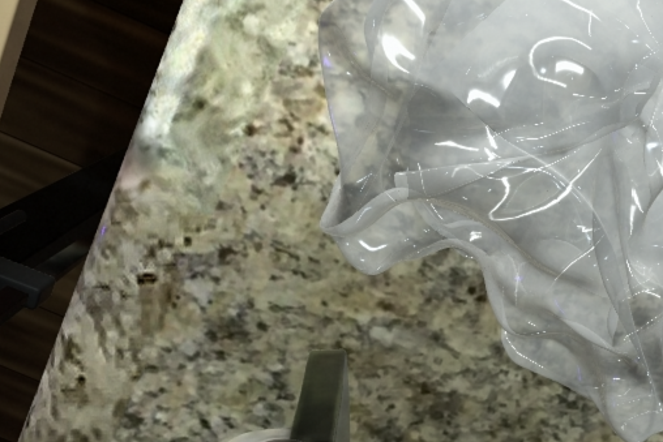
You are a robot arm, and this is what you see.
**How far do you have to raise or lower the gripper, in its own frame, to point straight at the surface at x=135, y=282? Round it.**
Shift 4 cm down.

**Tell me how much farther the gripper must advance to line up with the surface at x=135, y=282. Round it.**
I'd say 17 cm.

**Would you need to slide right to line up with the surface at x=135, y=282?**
no

